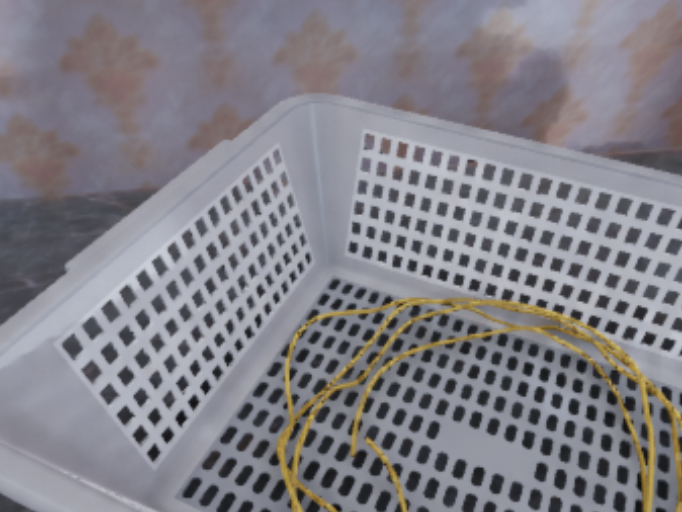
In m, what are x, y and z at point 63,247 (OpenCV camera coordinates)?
(-0.195, -0.002, 0.388)

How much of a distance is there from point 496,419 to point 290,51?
0.299 m

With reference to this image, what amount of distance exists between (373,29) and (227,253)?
228mm

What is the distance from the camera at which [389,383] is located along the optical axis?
294 millimetres

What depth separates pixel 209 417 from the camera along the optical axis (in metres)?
0.272

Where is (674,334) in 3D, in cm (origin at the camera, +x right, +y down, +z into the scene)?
(19.1, 4.6, 29.4)

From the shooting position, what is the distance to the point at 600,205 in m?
0.443

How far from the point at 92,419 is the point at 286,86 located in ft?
0.978

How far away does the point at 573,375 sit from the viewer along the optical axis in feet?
0.985

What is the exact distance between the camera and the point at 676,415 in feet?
0.800

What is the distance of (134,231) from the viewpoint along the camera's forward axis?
0.231m

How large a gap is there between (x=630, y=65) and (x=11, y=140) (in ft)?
1.642

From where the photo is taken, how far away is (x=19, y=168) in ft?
1.394

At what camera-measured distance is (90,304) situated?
21.0cm

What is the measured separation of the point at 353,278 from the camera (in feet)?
1.189

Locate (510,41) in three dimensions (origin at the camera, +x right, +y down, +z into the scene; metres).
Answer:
(0.135, -0.164, 0.442)

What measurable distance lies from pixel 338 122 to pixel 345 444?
18.9cm

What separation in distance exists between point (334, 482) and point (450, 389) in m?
0.089
